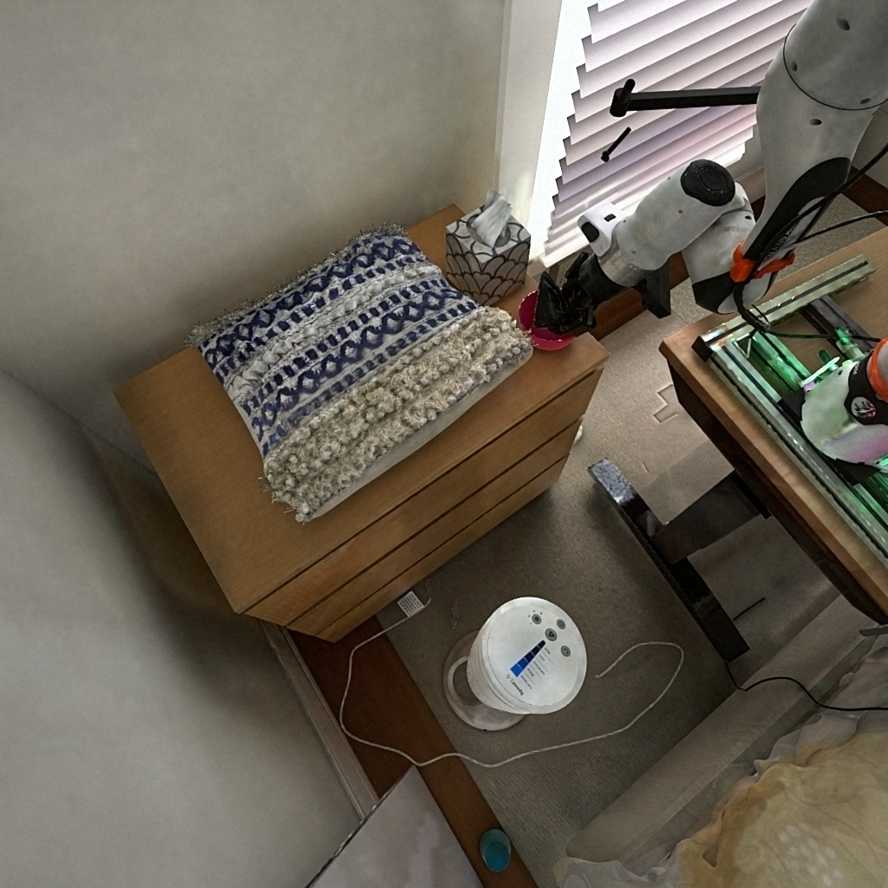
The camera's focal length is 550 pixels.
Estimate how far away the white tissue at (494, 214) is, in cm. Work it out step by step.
Physical span ≈ 8.4 cm
Edges: (483, 240), (504, 194)
Span in pixels = √((504 − 483)² + (240 − 194)²) = 51 px
Distance = focal length × physical span / span in pixels = 550 × 8.4 / 51 = 90.6 cm
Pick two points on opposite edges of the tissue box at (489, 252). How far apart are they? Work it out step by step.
Physical span ≈ 18.1 cm
Edges: (448, 277), (527, 230)
Span in pixels = √((527 − 448)² + (277 − 230)²) = 92 px
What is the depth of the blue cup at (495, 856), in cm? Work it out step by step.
Physical span ≈ 9.5 cm
Edges: (495, 829), (495, 871)
Span in pixels = 871 − 829 = 42 px
Distance = focal length × physical span / span in pixels = 550 × 9.5 / 42 = 124.4 cm
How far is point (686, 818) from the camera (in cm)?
99.9
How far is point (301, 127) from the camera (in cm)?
89.7
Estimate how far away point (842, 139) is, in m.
0.535
